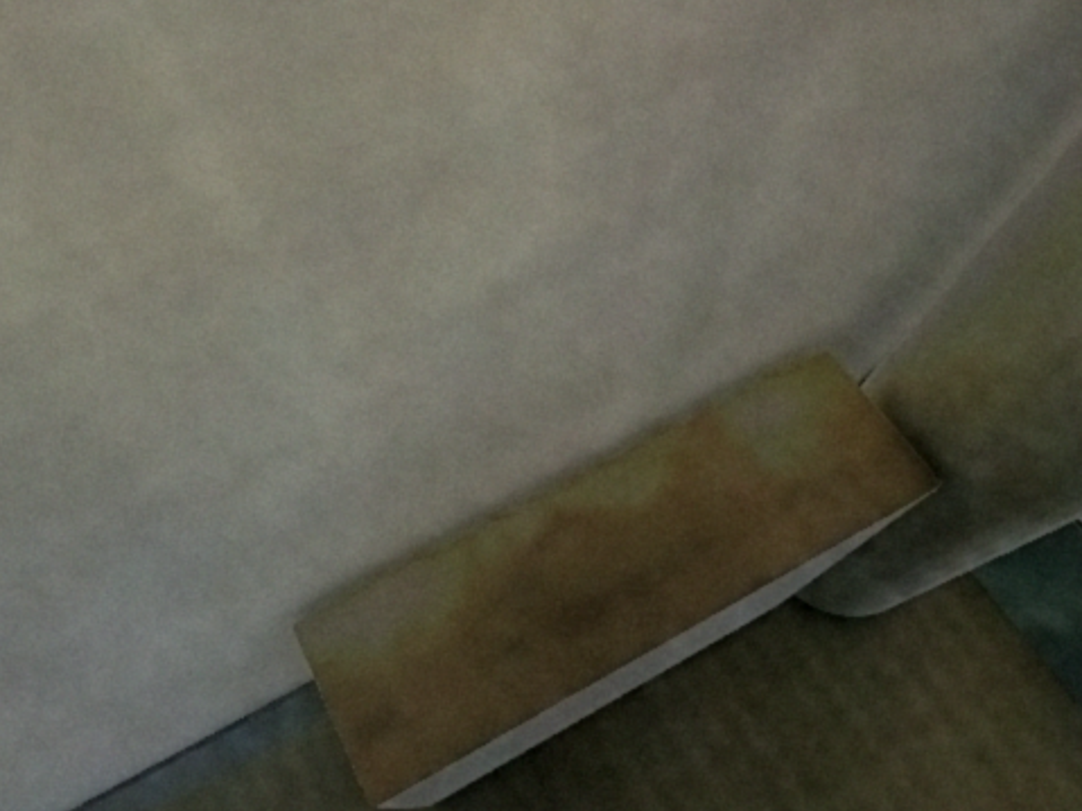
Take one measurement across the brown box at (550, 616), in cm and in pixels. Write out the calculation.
Real size ≈ 27.4 cm
Opposite edges: (336, 727), (903, 436)
Size in the image = √((903 - 336)² + (727 - 436)²) = 637 px
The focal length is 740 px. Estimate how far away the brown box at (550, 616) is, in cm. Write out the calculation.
Depth = focal length · real size / size in the image = 740 · 27.4 / 637 = 31.8 cm
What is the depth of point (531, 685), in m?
0.29
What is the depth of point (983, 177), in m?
0.29
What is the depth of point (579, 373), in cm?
25.4
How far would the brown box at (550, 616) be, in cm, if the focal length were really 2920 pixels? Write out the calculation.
Depth = focal length · real size / size in the image = 2920 · 27.4 / 637 = 125.6 cm
